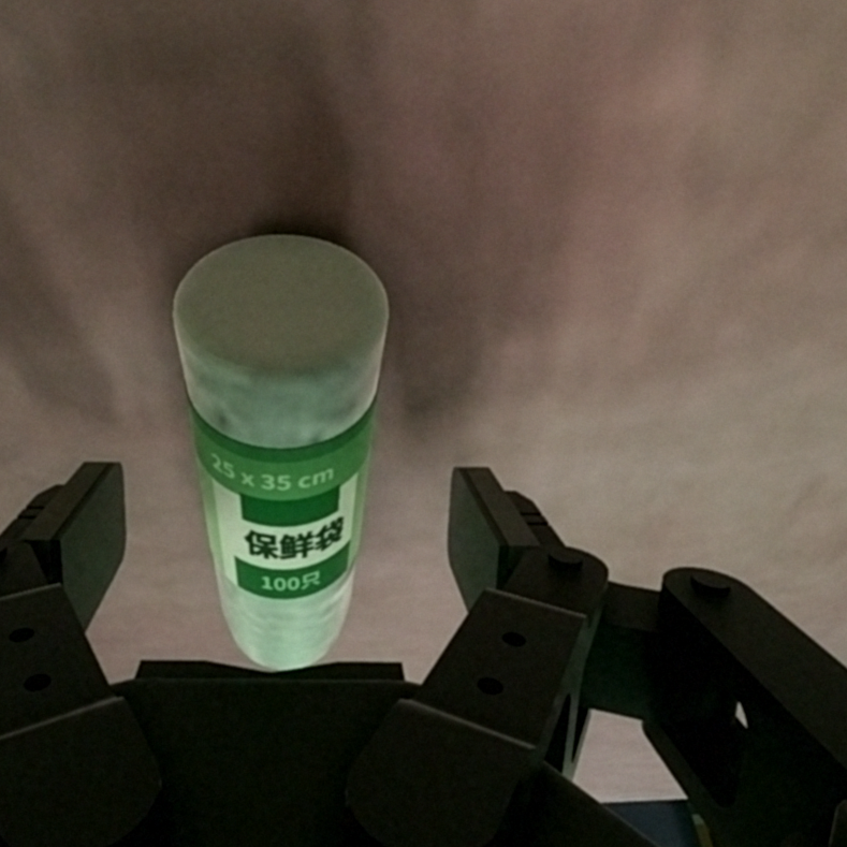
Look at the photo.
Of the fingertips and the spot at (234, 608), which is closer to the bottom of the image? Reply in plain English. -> The spot at (234, 608) is nearer the bottom of the image than the fingertips.
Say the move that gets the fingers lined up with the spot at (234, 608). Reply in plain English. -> Just 0.5in to the left and 1.2in down.
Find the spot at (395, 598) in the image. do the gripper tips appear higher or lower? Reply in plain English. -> The gripper tips are higher in the image.
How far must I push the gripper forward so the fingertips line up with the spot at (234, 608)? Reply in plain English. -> 0.4in from the fingertips.
